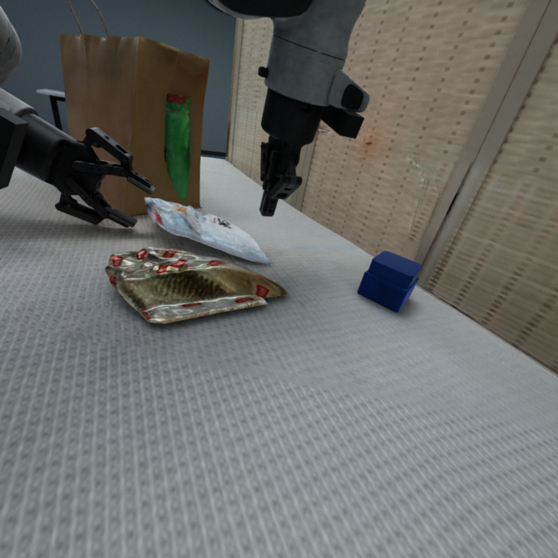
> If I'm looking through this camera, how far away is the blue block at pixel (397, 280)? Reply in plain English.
Looks like 37.2 centimeters.
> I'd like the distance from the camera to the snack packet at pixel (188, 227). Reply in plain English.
41.9 centimeters.
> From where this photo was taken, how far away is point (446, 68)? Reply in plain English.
About 53.2 centimeters.
